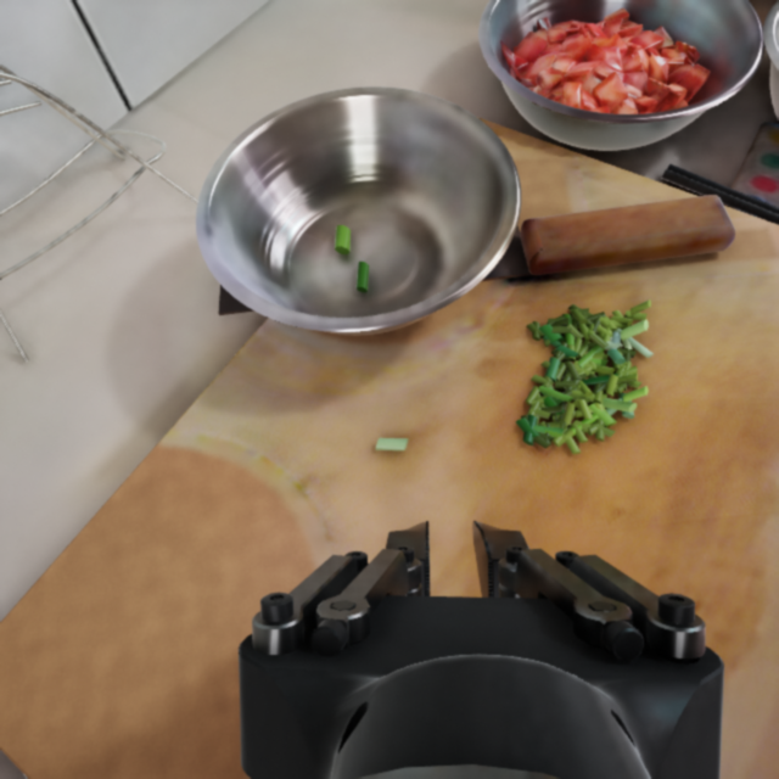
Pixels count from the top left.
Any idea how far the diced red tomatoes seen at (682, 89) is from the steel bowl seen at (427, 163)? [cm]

roughly 19.9 cm

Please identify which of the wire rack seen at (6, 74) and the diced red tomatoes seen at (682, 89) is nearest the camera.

The wire rack is in front.

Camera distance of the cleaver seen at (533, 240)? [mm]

About 337 mm from the camera.

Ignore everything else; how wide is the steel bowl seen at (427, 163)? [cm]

I'd put it at 16.4 cm.

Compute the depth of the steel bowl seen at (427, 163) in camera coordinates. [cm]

That's 36.2 cm.

